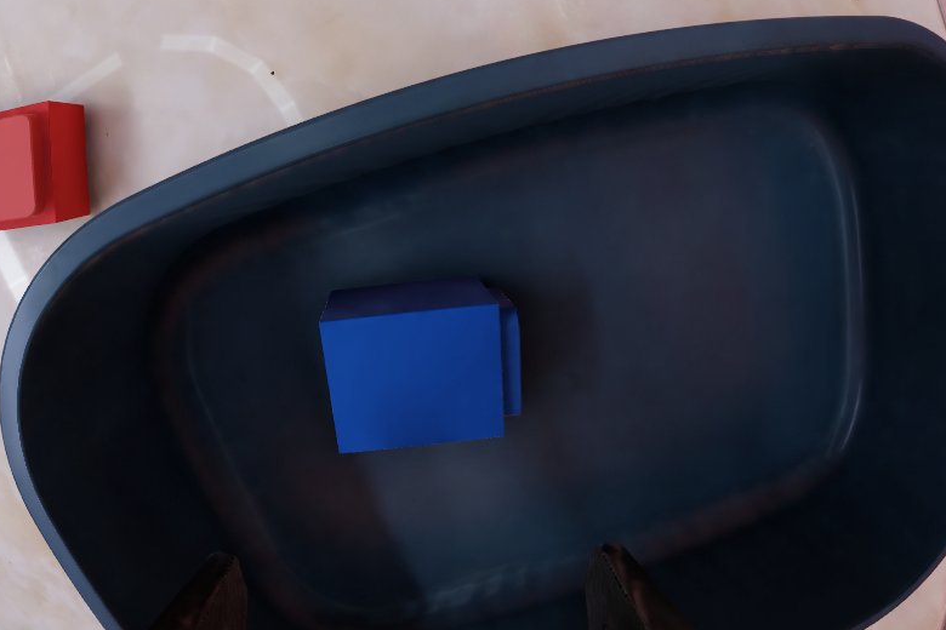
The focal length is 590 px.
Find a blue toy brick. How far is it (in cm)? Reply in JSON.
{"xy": [422, 336], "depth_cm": 12.5}
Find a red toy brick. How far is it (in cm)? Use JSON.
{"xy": [4, 175], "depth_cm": 11.8}
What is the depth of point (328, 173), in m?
0.118
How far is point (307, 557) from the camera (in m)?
0.184
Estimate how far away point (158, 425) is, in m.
0.155
